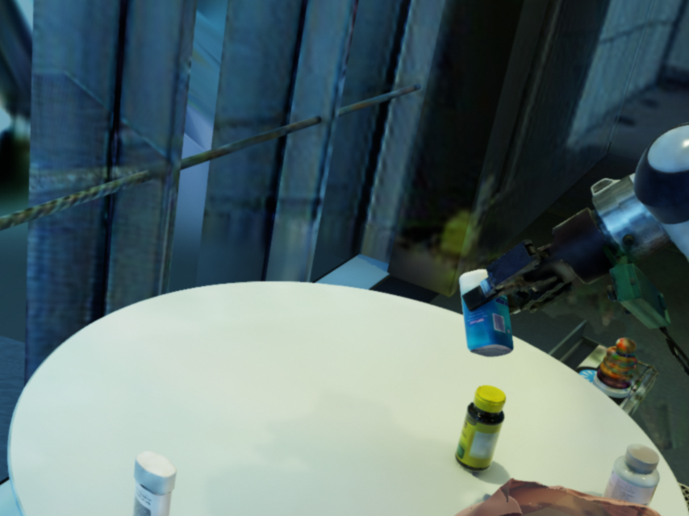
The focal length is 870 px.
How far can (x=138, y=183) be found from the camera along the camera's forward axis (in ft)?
7.764

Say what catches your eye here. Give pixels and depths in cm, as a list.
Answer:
- yellow bottle (471, 458): 115.2 cm

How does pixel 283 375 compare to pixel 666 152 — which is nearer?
pixel 666 152

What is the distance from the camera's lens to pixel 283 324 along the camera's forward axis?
4.747 ft

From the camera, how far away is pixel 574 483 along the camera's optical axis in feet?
3.857

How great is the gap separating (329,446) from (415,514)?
0.516 feet

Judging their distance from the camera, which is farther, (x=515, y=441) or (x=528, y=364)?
(x=528, y=364)

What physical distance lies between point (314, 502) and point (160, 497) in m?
0.236

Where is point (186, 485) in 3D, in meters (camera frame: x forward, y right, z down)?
(1.039, -0.189, 0.273)

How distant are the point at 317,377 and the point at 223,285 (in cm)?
31.5

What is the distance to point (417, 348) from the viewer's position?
1.447 metres

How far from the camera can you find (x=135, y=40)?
2.315 meters

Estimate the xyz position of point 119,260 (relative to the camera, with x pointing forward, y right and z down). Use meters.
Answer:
(2.566, -0.663, 0.008)

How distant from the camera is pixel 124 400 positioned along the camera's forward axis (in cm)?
117.6

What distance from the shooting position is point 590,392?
1410mm

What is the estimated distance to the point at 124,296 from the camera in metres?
2.598

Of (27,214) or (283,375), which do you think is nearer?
(283,375)

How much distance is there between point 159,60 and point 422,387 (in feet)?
4.407
